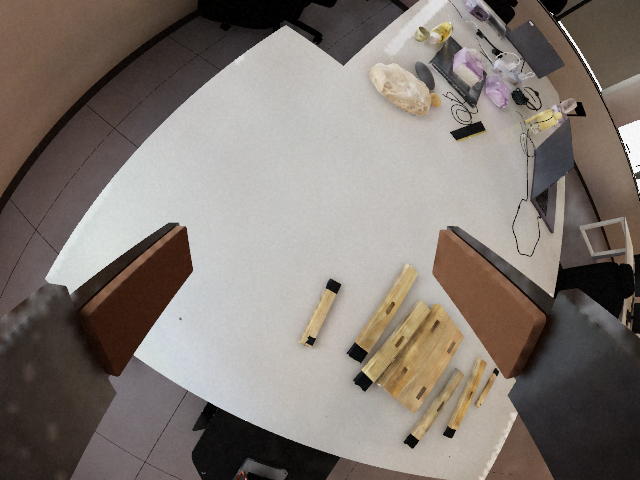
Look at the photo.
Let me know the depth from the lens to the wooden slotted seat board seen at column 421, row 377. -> Maybe 23 in.
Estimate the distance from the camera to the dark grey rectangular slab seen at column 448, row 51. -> Estimated at 33 in.
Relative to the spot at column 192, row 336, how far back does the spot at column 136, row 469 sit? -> Roughly 16 in.
